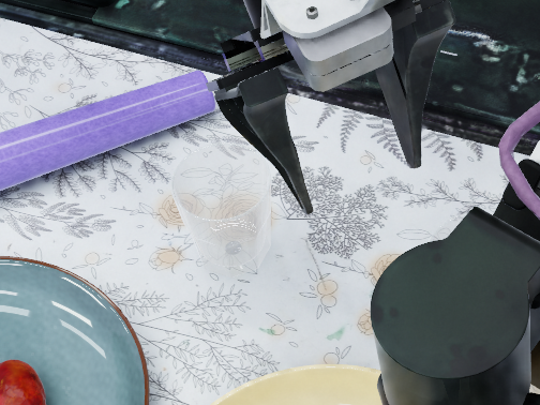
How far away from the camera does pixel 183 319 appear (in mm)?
944

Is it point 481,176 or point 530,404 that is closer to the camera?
point 530,404

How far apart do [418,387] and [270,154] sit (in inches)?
12.02

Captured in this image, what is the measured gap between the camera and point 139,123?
101.4cm

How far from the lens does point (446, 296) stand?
1.778ft

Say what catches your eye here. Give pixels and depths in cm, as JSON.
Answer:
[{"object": "clear cup", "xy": [219, 185], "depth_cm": 95.9}, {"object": "purple cylinder", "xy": [110, 121], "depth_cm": 100.8}, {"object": "red brown chicken drumstick", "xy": [16, 394], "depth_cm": 88.1}]

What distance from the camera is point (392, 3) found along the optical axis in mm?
679

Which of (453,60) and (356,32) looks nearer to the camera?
(356,32)

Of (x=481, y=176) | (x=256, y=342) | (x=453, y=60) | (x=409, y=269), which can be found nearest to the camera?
(x=409, y=269)

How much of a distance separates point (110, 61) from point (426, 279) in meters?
0.574

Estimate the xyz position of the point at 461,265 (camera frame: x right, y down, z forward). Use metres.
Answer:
(0.069, 0.022, 0.548)

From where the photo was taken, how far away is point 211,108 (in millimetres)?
1031

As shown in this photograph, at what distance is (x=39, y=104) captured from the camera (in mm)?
1062

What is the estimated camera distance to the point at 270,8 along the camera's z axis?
2.230 feet

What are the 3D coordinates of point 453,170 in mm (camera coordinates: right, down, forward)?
(119, -21, 995)

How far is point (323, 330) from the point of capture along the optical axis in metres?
0.930

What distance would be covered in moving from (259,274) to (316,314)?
0.047 meters

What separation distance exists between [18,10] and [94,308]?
0.303 meters
